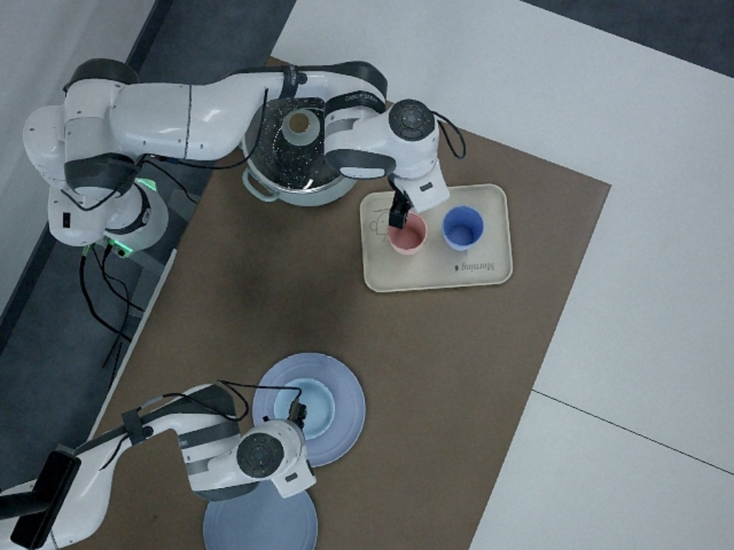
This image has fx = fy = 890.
Could a parallel gripper set to 4 cm close around the blue cup near column 462, row 218?
(a) No
(b) Yes

(a)

how far is it the light green pot near column 336, row 190 to the blue cup near column 462, row 218
(a) 15 cm
(b) 26 cm

(b)

